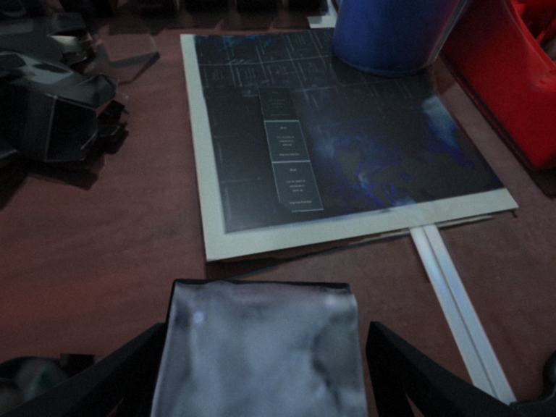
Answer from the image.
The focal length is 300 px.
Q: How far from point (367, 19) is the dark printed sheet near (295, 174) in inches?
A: 5.9
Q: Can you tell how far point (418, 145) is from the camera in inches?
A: 9.3
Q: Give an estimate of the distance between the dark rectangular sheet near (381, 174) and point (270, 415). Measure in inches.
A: 7.5
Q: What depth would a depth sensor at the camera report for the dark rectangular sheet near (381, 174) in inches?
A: 8.6
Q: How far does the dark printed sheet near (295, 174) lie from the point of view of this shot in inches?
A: 8.3
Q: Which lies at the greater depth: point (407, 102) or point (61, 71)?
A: point (407, 102)
